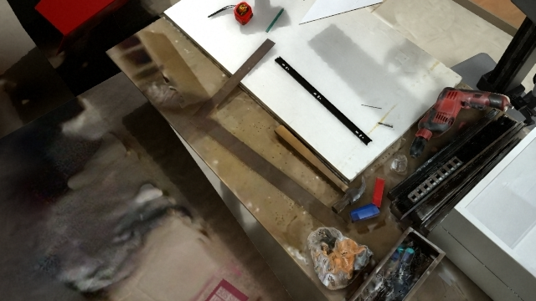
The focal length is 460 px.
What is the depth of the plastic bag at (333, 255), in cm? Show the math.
Physical size ≈ 16.7 cm
Endpoints: (309, 235), (356, 275)
Size in the image = sqrt((356 - 309)^2 + (275 - 235)^2) = 62 px
Distance from the camera = focal length * physical size / size in the image = 460 * 16.7 / 62 = 123.9 cm
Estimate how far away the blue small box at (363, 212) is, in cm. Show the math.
Physical size ≈ 8.4 cm
Endpoints: (350, 217), (377, 208)
Size in the image = sqrt((377 - 350)^2 + (217 - 208)^2) = 28 px
Distance from the camera = focal length * physical size / size in the image = 460 * 8.4 / 28 = 138.0 cm
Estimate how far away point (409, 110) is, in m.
1.485
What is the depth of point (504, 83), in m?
2.035
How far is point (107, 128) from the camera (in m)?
1.771
